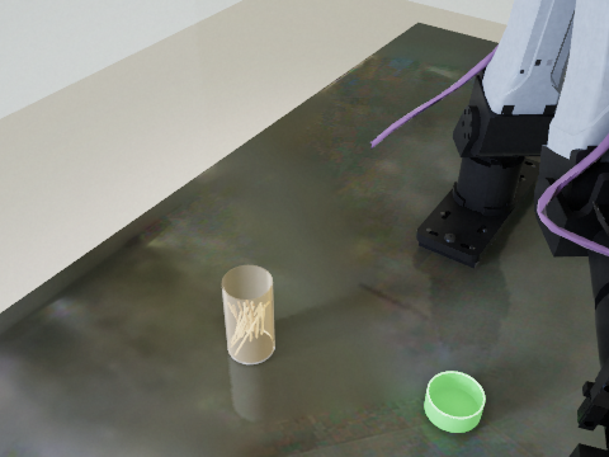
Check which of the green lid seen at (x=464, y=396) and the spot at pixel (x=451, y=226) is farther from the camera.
The spot at pixel (x=451, y=226)
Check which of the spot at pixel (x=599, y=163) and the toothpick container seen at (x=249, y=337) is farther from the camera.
The toothpick container seen at (x=249, y=337)
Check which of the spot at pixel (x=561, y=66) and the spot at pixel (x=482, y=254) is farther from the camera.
The spot at pixel (x=482, y=254)
